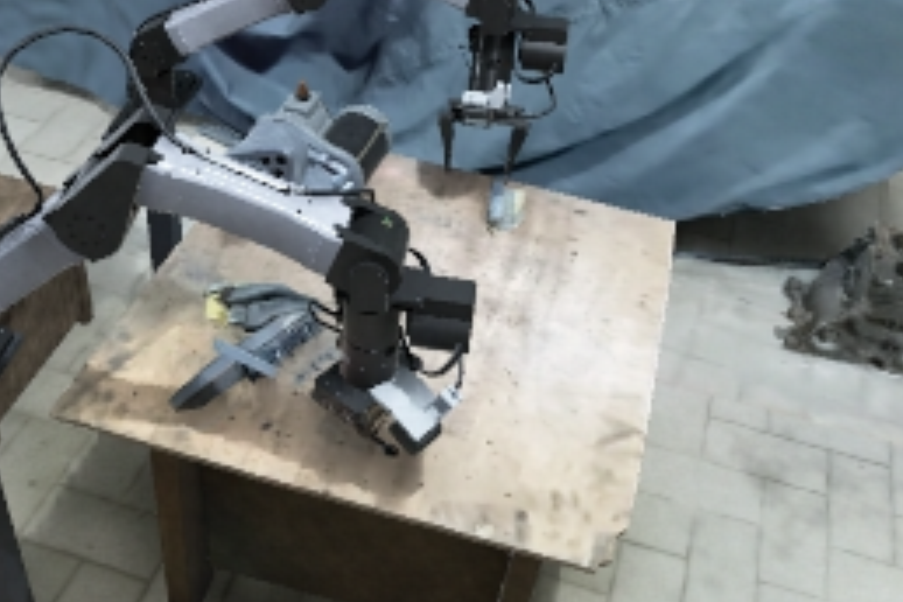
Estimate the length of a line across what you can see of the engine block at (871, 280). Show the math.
Real size ≈ 26.6 cm
Edges: (871, 227), (871, 364)
Size in pixels = 364 − 227 = 137 px
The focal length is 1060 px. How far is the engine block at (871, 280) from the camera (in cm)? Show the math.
Depth = focal length × real size / size in pixels = 1060 × 26.6 / 137 = 205.8 cm
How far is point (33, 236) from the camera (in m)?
0.972
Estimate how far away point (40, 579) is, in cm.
155.2
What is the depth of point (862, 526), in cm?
178.0
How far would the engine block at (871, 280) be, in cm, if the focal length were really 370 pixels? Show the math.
Depth = focal length × real size / size in pixels = 370 × 26.6 / 137 = 71.8 cm
